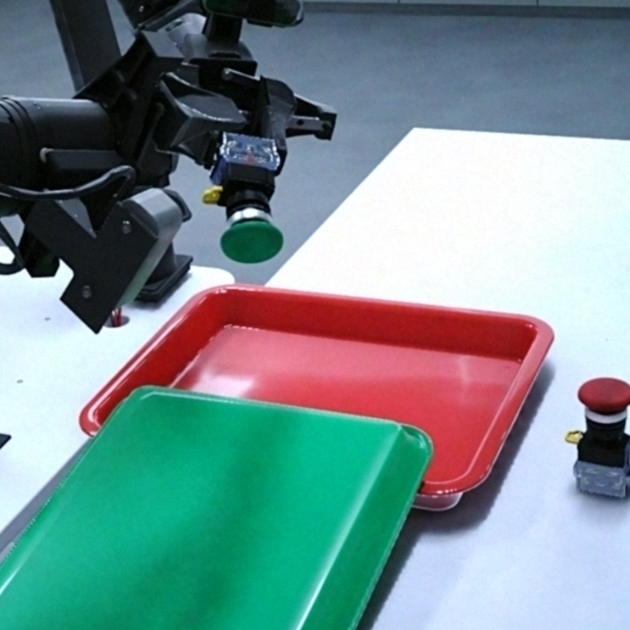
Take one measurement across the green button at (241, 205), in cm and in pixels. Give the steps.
Physical span ≈ 8.0 cm
Edge pixels: (238, 134), (245, 263)
Span in the image = sqrt((245 - 238)^2 + (263 - 134)^2) = 129 px
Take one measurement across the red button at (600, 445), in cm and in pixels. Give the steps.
Physical span ≈ 8.1 cm
Edge pixels: (599, 377), (602, 494)
Span in the image = sqrt((602 - 599)^2 + (494 - 377)^2) = 117 px
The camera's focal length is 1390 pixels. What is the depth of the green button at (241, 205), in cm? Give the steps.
Distance = focal length * physical span / span in the image = 1390 * 8.0 / 129 = 86.2 cm
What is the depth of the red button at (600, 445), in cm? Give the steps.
Distance = focal length * physical span / span in the image = 1390 * 8.1 / 117 = 96.2 cm
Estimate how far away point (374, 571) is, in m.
0.864
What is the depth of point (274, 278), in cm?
130.3
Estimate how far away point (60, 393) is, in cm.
116.1
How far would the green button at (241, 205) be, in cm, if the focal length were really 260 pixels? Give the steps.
Distance = focal length * physical span / span in the image = 260 * 8.0 / 129 = 16.1 cm
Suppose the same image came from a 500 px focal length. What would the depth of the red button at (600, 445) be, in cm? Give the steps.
Distance = focal length * physical span / span in the image = 500 * 8.1 / 117 = 34.6 cm
